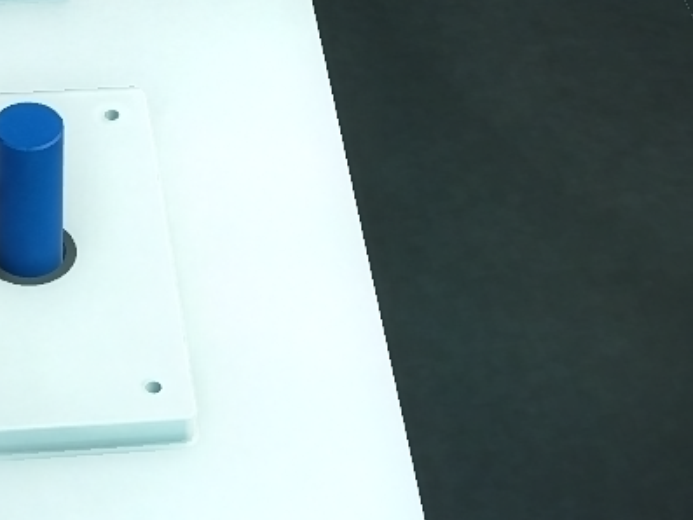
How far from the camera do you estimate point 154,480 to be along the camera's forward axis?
75.6 centimetres

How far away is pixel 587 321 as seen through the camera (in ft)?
2.65

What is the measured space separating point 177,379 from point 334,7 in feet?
0.50

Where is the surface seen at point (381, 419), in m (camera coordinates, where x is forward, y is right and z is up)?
(0.774, 0.008, -0.036)

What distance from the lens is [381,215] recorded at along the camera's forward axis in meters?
0.83

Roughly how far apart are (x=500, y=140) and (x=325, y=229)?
60 mm

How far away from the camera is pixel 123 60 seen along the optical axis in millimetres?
854

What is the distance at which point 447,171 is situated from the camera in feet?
2.76

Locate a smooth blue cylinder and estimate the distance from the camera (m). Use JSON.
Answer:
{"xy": [32, 131], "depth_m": 0.762}

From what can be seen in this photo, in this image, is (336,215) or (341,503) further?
(336,215)

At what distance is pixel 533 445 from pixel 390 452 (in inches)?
1.40

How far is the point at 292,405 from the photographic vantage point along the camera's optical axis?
775 millimetres

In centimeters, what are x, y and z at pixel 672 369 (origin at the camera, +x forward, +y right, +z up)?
(80.0, 7.7, -2.6)

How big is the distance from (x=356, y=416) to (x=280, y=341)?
2.9 cm

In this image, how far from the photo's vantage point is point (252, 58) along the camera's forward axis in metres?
0.86

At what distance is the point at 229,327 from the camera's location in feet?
2.60
